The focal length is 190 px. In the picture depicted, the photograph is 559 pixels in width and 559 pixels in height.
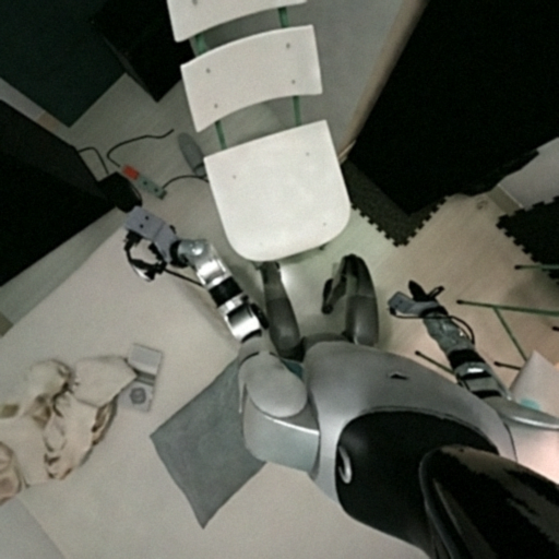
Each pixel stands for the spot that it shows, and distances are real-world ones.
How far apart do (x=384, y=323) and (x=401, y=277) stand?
0.274 m

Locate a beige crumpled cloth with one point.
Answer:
(62, 429)

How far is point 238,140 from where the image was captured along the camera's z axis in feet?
3.647

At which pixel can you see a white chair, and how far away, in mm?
(256, 188), 690 mm

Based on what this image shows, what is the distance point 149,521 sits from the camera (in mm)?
636

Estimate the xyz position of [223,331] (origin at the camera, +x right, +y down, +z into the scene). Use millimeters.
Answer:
(-200, 185, 692)

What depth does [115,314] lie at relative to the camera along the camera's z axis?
68.0 cm

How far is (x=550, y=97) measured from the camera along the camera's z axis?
46.5cm

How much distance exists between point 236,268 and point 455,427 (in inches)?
40.20

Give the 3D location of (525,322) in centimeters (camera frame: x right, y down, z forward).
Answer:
(137.3, 24.1, 108.3)

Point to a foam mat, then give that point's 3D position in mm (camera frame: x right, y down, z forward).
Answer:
[387, 210], at (603, -388, 1088)

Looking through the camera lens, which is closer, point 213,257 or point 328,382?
point 328,382

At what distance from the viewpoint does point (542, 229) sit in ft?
3.157

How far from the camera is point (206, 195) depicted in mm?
1106

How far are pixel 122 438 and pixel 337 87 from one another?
145.7 cm

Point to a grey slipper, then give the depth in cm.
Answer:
(195, 163), 105.1 cm

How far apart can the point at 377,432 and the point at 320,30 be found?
103.5cm

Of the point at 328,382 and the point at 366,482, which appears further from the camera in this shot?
the point at 328,382

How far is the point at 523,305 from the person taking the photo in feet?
3.559

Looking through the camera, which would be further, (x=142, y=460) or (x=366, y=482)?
(x=142, y=460)

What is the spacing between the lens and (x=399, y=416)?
19.2 centimetres
